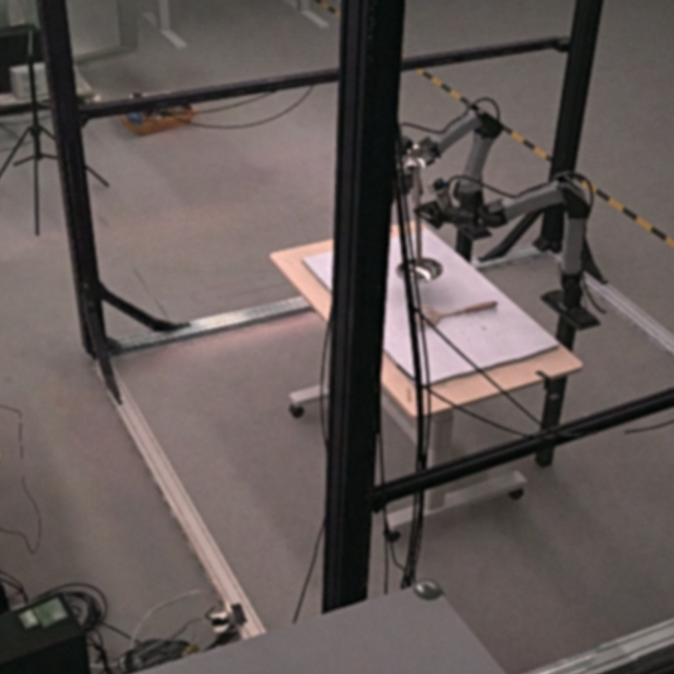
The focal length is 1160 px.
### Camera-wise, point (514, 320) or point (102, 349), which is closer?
Point (514, 320)

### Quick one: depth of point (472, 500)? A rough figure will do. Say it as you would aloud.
Three hundred seventy-eight centimetres

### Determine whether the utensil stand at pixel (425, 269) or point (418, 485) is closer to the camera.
Point (418, 485)

